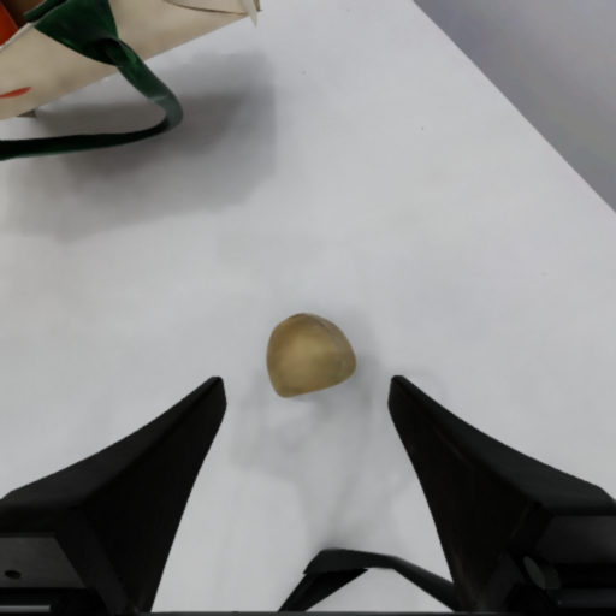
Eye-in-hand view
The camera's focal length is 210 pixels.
<question>Looking at this photo, what's the depth of the surface at [155, 466]?</question>
<answer>2.5 in.</answer>
<question>what depth is the brown potato at [298, 354] at</question>
<answer>4.6 in.</answer>
<question>How far is the brown potato at [298, 354] to the surface at [276, 366]?</question>
<answer>0.7 in.</answer>
<question>depth of the surface at [98, 1]</question>
<answer>3.4 in.</answer>
<question>Work out which of the surface at [285, 327] and the surface at [495, 452] is closer to the camera.</question>
<answer>The surface at [495, 452].</answer>
<question>Distance of the surface at [111, 538] from the lens?</question>
<answer>1.9 in.</answer>
<question>how far apart the surface at [98, 1] and the surface at [27, 55]</question>
<answer>2.4 in.</answer>
<question>how far away is the surface at [285, 327] from the surface at [155, 466]</question>
<answer>3.3 in.</answer>
